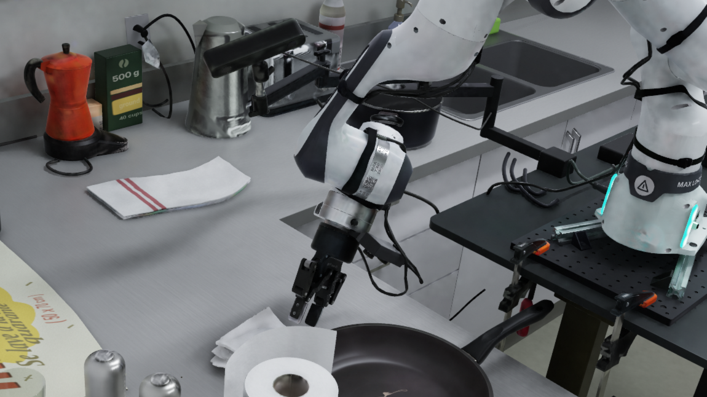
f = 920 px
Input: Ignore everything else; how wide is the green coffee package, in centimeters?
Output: 11
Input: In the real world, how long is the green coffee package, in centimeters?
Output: 20
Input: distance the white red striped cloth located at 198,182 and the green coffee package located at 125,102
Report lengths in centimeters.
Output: 36
